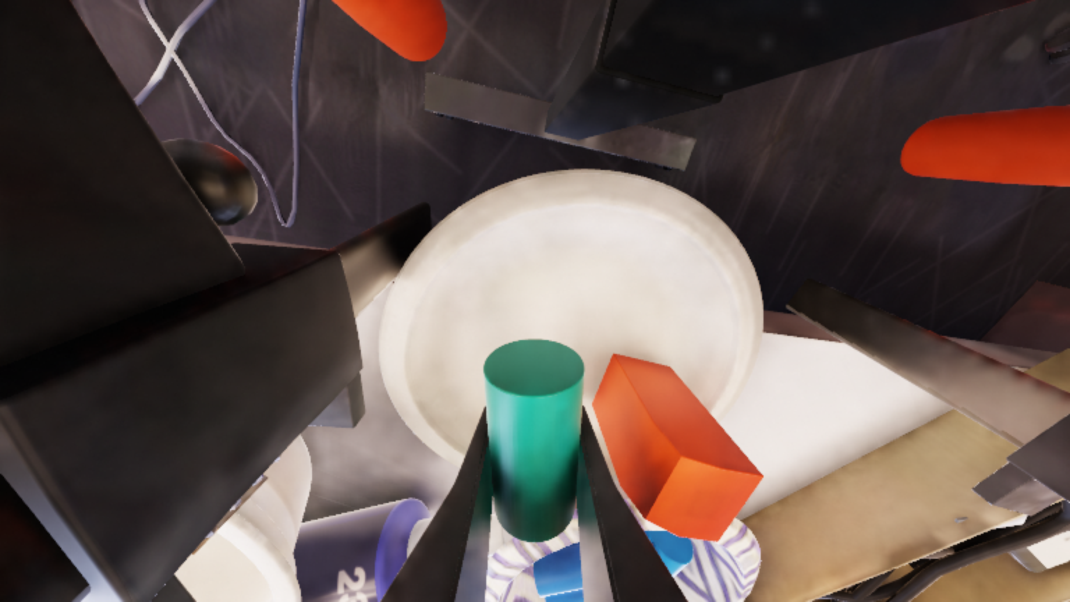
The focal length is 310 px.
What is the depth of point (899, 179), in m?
0.847
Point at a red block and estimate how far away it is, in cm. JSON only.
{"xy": [687, 499], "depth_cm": 9.3}
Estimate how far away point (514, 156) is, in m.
0.788
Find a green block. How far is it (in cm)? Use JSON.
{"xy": [521, 422], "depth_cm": 8.1}
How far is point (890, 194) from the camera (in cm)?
86.4
